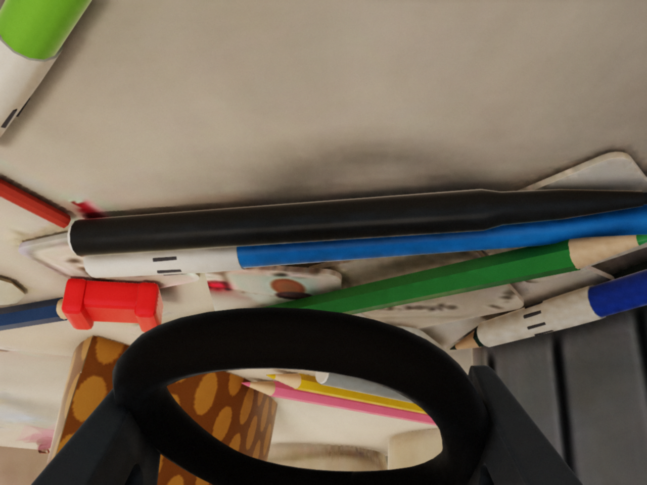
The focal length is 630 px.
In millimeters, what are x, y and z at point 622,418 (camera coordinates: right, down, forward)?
(83, 49, 175)

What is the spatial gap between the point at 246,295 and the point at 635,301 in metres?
0.108

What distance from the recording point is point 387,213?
0.135 metres

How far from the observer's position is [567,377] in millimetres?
193

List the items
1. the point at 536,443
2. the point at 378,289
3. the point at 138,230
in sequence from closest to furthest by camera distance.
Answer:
1. the point at 536,443
2. the point at 138,230
3. the point at 378,289

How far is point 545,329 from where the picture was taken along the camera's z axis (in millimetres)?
185

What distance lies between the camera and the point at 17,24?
8.6 centimetres

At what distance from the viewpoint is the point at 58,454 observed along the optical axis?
0.082 metres

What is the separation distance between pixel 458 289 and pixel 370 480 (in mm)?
51

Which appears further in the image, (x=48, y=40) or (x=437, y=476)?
(x=437, y=476)

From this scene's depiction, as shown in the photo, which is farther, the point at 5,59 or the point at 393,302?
the point at 393,302

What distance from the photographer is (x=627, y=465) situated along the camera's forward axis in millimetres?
170

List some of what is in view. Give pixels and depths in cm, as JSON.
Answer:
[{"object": "green pencil", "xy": [520, 267], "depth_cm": 14.2}, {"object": "thin red pencil", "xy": [50, 213], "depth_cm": 14.7}, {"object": "black marker", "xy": [417, 210], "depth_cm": 13.4}, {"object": "red pencil sharpener", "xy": [75, 305], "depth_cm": 17.7}, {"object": "black ring", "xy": [348, 334], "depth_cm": 7.5}]

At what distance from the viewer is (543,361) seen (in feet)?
0.664

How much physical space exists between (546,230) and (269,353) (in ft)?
0.274

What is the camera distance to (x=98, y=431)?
8.6cm

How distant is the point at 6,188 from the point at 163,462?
0.158 meters

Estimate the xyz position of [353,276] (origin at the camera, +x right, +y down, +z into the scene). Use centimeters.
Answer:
(0.8, 1.0, 17.8)
